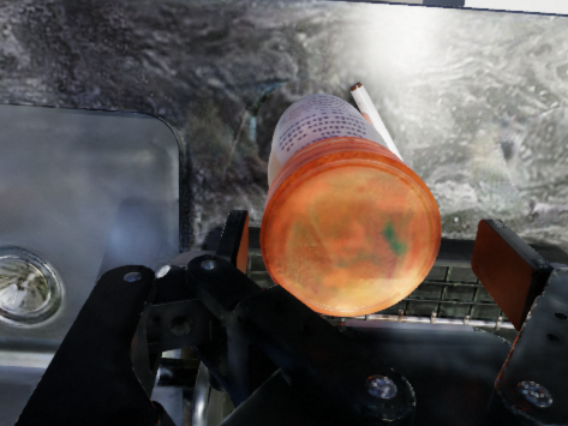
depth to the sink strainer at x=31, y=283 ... 571 millimeters.
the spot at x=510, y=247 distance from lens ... 133 millimeters.
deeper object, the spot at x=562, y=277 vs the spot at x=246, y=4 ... The spot at x=246, y=4.
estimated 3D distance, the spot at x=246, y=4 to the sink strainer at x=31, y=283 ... 488 millimeters.
